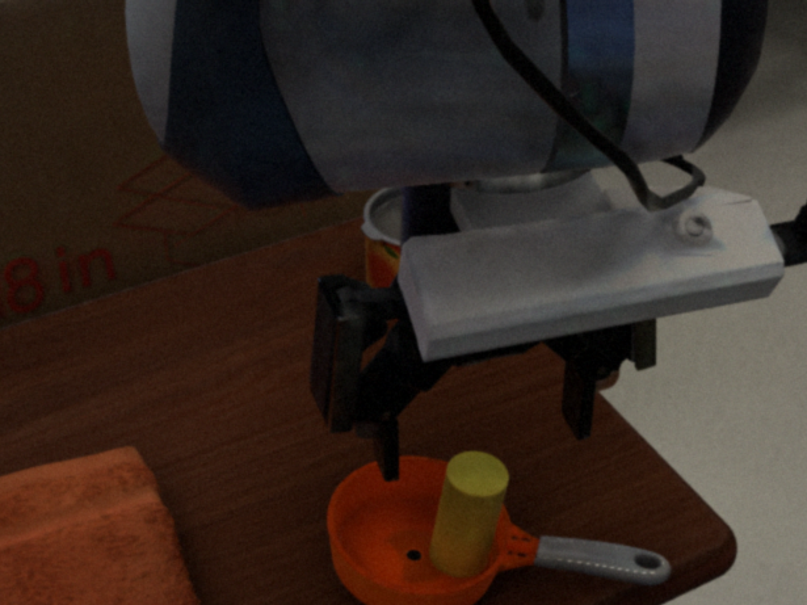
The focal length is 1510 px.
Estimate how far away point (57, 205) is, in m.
0.883
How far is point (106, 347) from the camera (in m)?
0.856
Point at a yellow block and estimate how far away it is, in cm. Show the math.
Pixel: (455, 534)
Endpoints: (438, 507), (497, 521)
Apparent size = sqrt((497 - 438)^2 + (521 - 507)^2) = 61 px
True size: about 2.9 cm
Distance from the camera = focal length * true size / apparent size = 1510 * 2.9 / 61 = 71.8 cm
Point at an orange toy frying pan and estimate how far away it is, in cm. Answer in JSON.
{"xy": [364, 537], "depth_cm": 74.7}
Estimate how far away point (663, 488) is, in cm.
79.8
